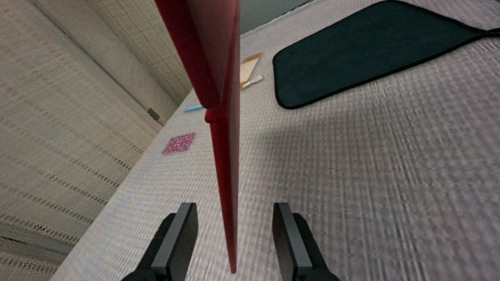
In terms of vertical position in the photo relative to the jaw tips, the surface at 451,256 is further down.
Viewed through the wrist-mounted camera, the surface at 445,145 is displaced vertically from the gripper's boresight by 0.003 metres up.
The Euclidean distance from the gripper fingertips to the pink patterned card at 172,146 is 0.428 metres.
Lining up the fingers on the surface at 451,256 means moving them 0.164 metres right and 0.058 metres down.
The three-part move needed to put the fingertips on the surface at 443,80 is 0.265 metres right, 0.065 metres up and 0.178 metres forward.
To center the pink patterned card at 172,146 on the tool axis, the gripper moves 0.173 metres left and 0.107 metres down.
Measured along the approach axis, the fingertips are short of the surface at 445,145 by 0.102 metres.
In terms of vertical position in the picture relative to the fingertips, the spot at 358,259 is further down.
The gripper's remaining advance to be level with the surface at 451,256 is 0.027 metres.
